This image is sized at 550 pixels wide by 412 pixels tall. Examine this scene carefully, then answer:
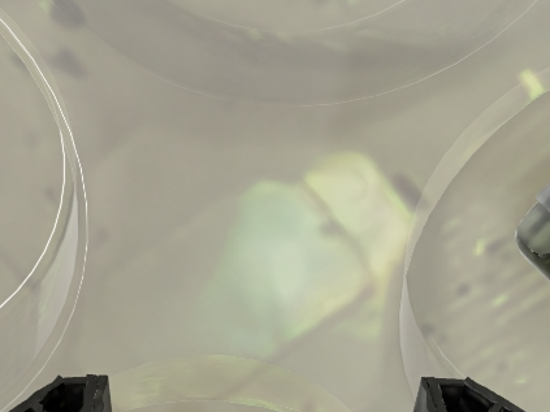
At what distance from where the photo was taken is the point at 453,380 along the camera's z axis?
10.5cm

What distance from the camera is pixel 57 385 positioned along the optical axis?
0.10 m

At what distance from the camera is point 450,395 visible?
10.6 centimetres

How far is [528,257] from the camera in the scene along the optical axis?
0.18 metres

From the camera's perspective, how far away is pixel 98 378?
0.335ft

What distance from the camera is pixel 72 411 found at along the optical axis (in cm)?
10.4

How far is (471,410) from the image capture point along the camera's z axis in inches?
4.18
